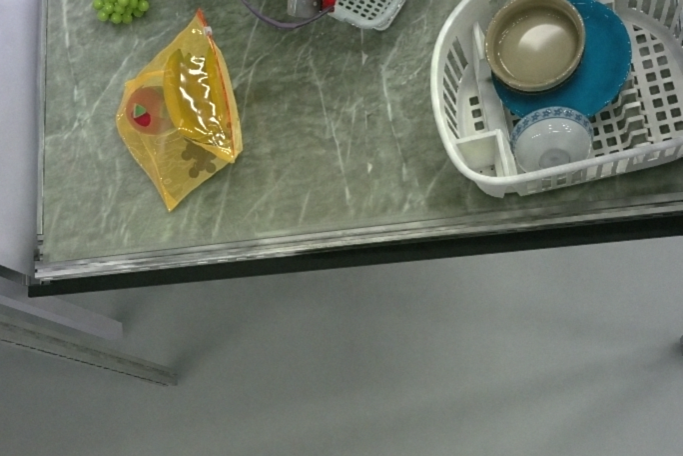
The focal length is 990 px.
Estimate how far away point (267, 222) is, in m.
1.67
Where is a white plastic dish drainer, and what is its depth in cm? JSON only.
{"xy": [499, 156], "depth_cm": 148.1}
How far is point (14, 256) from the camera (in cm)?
177.3
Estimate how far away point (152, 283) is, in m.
1.79
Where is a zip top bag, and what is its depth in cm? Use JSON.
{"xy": [182, 112], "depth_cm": 160.6}
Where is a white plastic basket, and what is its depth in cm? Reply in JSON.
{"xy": [391, 9], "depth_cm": 156.8}
